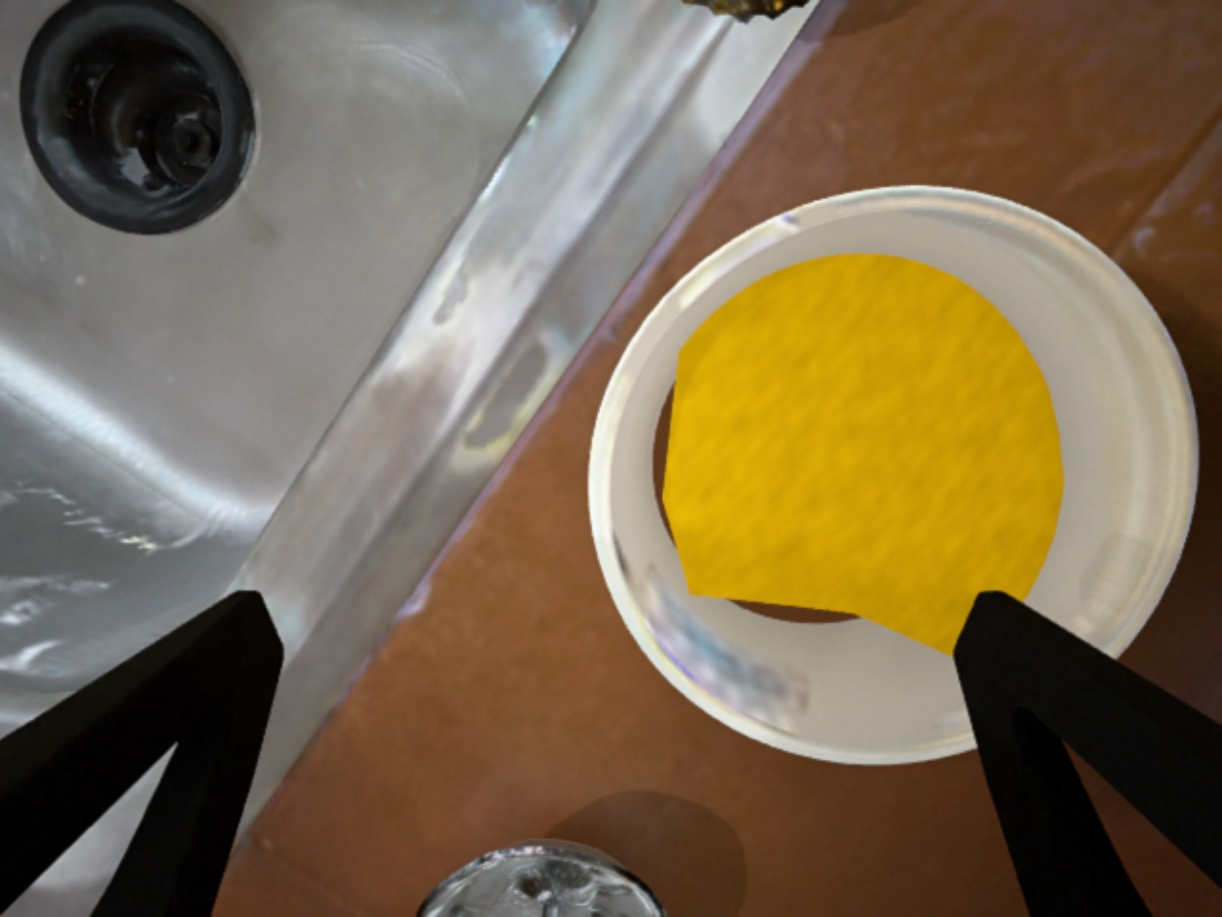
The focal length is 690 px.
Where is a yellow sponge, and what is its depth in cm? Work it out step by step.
Pixel: (850, 383)
Edge pixels: (828, 609), (909, 259)
Apparent size = sqrt((909 - 828)^2 + (609 - 259)^2) = 359 px
True size ≈ 7.8 cm
Depth = focal length * true size / apparent size = 690 * 7.8 / 359 = 15.0 cm
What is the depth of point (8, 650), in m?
0.251
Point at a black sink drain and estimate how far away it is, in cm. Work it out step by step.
Pixel: (138, 88)
Edge pixels: (21, 117), (253, 117)
Apparent size = 253 - 21 = 232 px
True size ≈ 11.7 cm
Depth = focal length * true size / apparent size = 690 * 11.7 / 232 = 34.8 cm
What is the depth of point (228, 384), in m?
0.361
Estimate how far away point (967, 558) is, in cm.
15.7
